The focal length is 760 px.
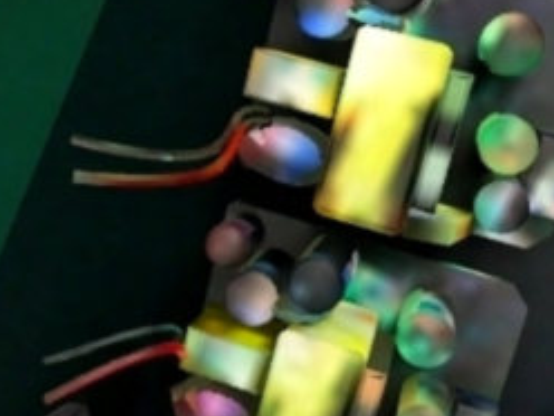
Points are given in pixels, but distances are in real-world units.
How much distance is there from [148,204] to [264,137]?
3.4 centimetres

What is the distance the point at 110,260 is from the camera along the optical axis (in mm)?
135

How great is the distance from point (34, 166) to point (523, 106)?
3.33 inches

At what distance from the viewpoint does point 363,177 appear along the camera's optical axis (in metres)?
0.095

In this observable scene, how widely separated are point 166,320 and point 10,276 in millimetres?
30

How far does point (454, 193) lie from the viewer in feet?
0.362

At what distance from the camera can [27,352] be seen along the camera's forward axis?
0.465 ft

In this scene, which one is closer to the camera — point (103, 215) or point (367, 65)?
point (367, 65)

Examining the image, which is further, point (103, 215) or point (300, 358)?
point (103, 215)

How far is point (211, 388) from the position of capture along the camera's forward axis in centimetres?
11.6

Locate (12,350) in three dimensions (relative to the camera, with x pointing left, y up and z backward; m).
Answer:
(0.048, -0.026, -0.142)

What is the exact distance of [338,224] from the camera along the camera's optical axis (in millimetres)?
119

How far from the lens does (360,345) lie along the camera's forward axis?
10.2cm

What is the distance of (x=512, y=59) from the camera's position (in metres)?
0.094

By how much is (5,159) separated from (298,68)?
0.213 ft

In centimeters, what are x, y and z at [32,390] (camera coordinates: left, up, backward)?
(4.5, -3.3, -14.3)

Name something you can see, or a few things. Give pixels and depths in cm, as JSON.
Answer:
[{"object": "circuit board", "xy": [318, 307], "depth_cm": 10.3}]
